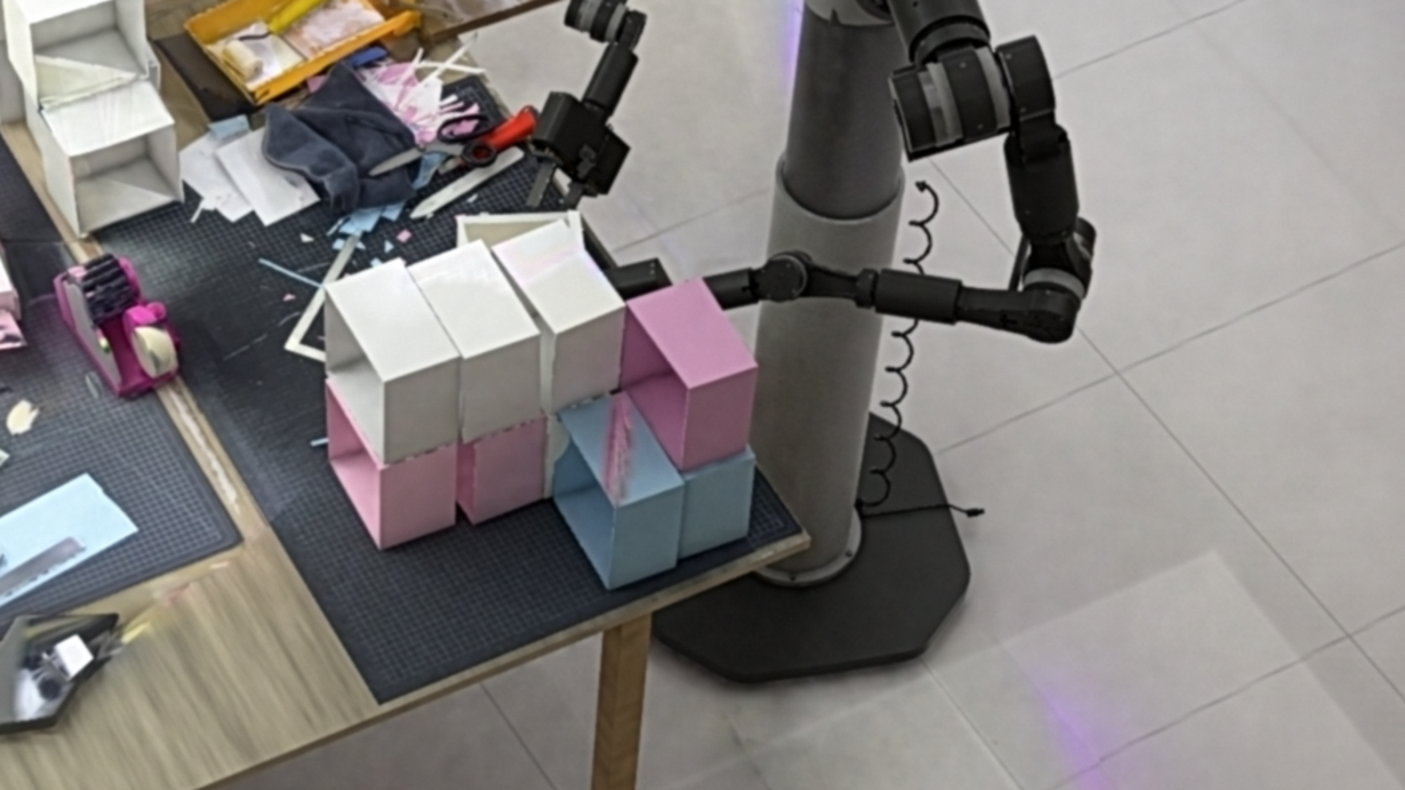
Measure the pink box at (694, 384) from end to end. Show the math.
Real size ~ 23.3 cm
Edge pixels: (638, 297), (738, 453)
Size in pixels = sqrt((738 - 638)**2 + (453 - 297)**2) = 185 px
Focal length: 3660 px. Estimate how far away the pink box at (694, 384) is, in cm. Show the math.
Depth = focal length * real size / size in pixels = 3660 * 23.3 / 185 = 461.0 cm
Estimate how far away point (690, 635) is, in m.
5.501
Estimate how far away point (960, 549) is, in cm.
563.5
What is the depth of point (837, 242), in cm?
500.5
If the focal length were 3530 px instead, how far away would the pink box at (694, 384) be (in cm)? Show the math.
Depth = focal length * real size / size in pixels = 3530 * 23.3 / 185 = 444.6 cm
